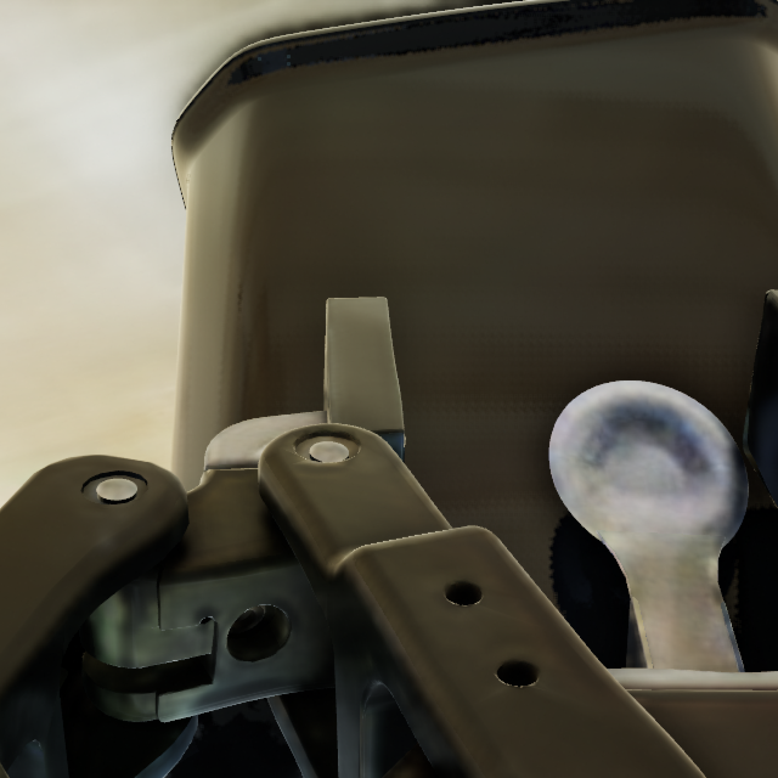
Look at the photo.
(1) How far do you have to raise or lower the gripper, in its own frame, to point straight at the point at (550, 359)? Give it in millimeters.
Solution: down by 10
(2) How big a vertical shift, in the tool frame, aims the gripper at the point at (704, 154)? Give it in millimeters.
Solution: up by 11
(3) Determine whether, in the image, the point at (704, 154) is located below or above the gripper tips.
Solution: above
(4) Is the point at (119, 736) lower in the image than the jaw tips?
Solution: yes
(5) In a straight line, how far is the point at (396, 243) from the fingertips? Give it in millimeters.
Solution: 52
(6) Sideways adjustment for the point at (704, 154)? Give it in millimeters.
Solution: right by 30
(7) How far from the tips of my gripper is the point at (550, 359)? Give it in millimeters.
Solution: 27
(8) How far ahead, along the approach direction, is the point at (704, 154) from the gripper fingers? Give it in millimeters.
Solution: 55
